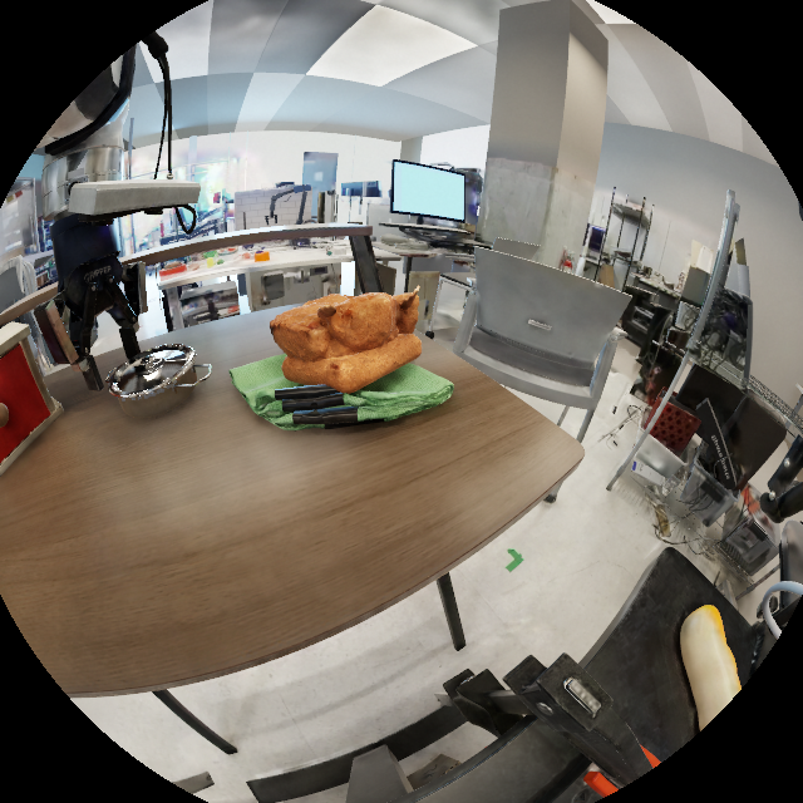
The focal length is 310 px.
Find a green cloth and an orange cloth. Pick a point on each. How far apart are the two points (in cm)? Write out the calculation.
Green cloth: pixel (340, 412), depth ≈ 21.8 cm
Orange cloth: pixel (340, 343), depth ≈ 21.7 cm
Offset in the image plane ≈ 5.0 cm
Depth offset = 21.8 − 21.7 = 0.1 cm
Straight-line distance = √(offset in the image plane² + depth offset²) = √(5.0² + 0.1²) = 5.0 cm
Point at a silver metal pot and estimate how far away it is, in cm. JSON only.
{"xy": [176, 389], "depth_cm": 22.1}
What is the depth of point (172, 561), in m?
0.124
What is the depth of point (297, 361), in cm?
23.8
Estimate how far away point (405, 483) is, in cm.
19.7
